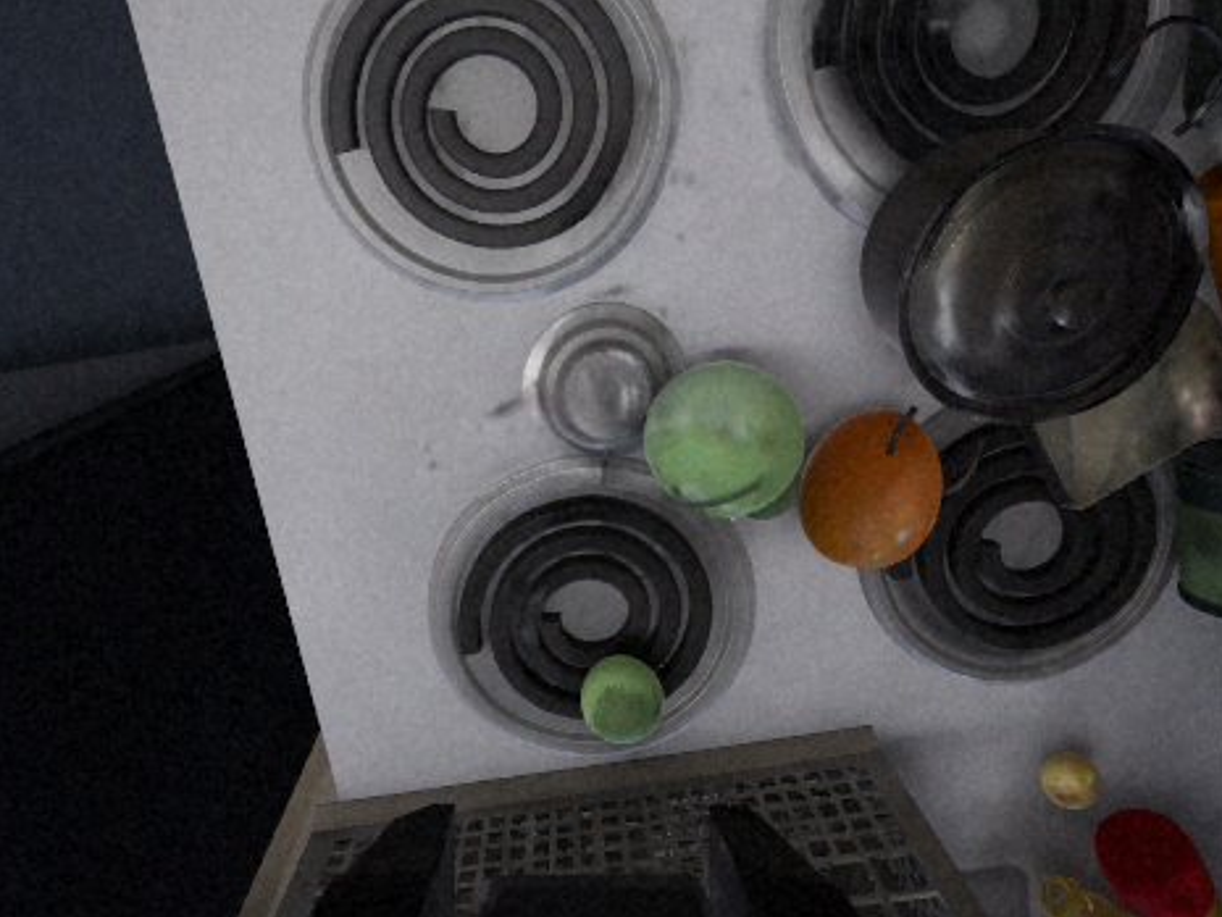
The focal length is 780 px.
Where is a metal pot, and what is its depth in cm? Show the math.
Position in the image: (902, 211)
Edge pixels: (1026, 129), (1044, 419)
Size in pixels = √((1044 − 1026)² + (419 − 129)²) = 291 px
True size ≈ 9.2 cm
Depth = focal length × true size ÷ size in pixels = 780 × 9.2 ÷ 291 = 24.7 cm
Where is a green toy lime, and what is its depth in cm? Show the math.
Position in the image: (613, 702)
Edge pixels: (591, 670), (651, 730)
Size in pixels = √((651 − 591)² + (730 − 670)²) = 85 px
True size ≈ 2.9 cm
Depth = focal length × true size ÷ size in pixels = 780 × 2.9 ÷ 85 = 26.6 cm
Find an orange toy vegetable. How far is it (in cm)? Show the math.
Position in the image: (902, 505)
Edge pixels: (871, 409), (871, 570)
Size in pixels = 570 − 409 = 161 px
True size ≈ 5.6 cm
Depth = focal length × true size ÷ size in pixels = 780 × 5.6 ÷ 161 = 27.1 cm
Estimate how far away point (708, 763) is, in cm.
31.8
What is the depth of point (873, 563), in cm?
25.5
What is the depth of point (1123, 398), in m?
0.273
